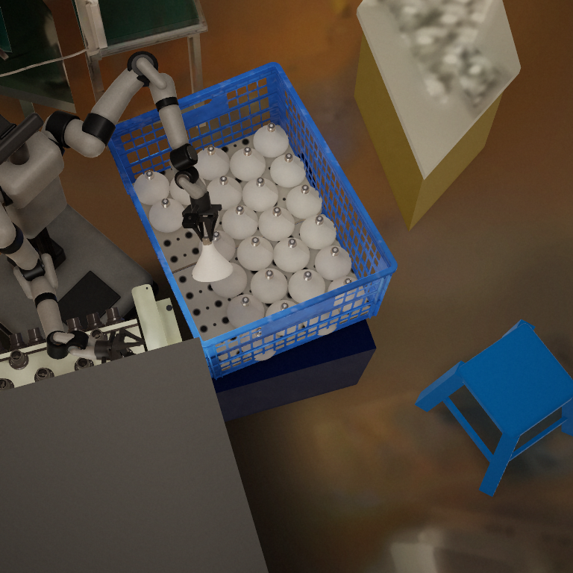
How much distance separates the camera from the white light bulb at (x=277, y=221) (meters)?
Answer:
4.49
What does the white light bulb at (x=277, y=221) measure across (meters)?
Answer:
0.12
